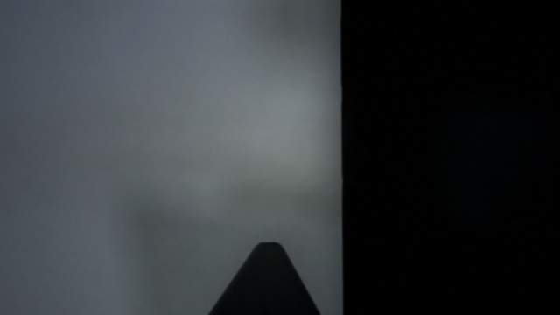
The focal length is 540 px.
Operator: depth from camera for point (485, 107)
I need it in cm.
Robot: ~7.2 centimetres
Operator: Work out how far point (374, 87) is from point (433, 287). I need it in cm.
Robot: ~3.3 centimetres
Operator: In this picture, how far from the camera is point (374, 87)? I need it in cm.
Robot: ~7.6 centimetres
